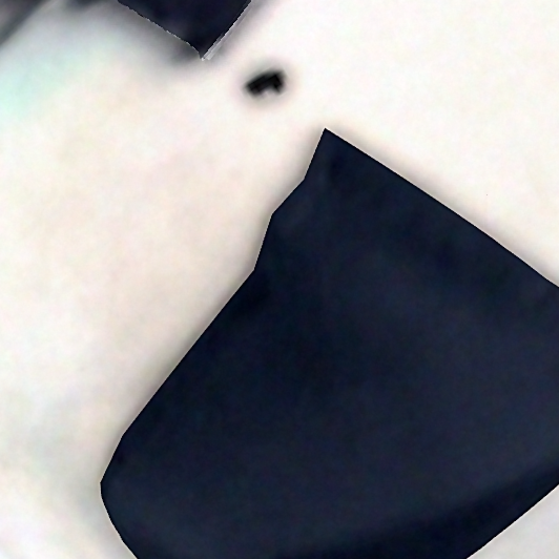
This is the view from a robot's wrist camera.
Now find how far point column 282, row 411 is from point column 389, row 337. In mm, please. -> 49 mm.
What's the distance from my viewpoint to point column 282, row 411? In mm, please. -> 189 mm.
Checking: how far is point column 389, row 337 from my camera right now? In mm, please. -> 181 mm.
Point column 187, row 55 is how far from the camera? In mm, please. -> 174 mm.
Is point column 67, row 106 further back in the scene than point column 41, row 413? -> No.
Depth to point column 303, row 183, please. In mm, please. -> 179 mm.
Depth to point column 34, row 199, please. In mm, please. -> 191 mm.
